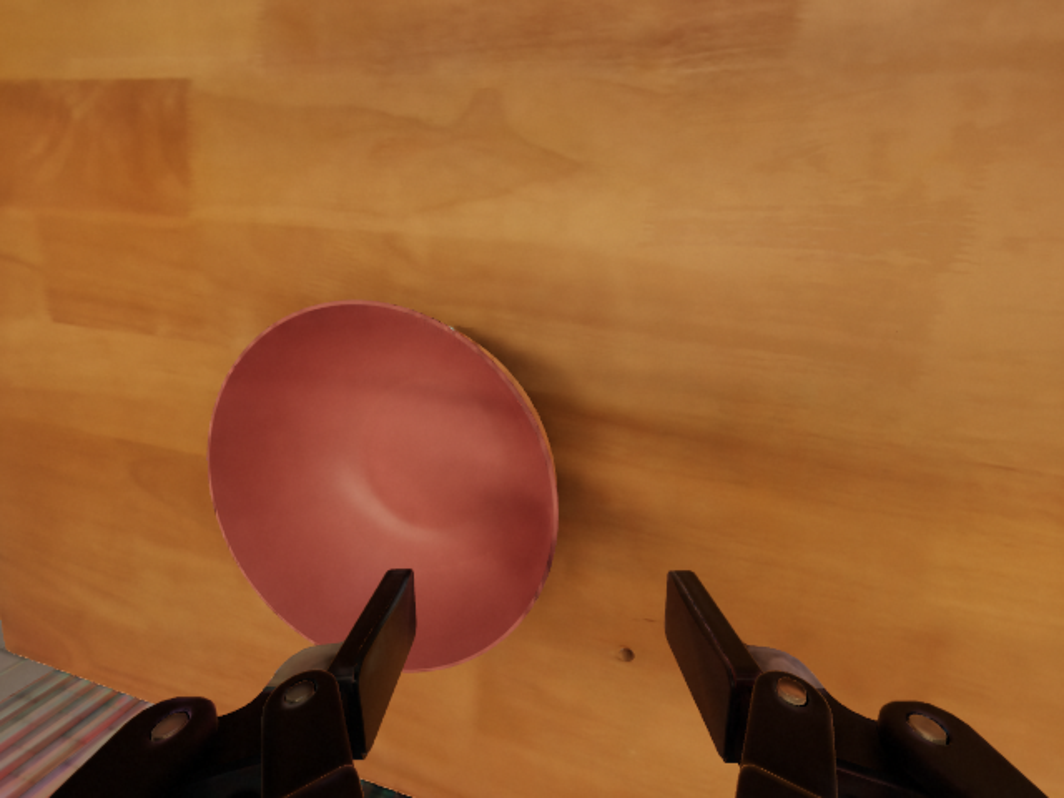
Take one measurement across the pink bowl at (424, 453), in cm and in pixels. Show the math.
Physical size ≈ 17.2 cm
Edges: (209, 426), (556, 540)
Apparent size = √((556 - 209)² + (540 - 426)²) = 365 px
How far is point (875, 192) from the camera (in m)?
0.175
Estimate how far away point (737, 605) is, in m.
0.216
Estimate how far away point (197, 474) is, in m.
0.283
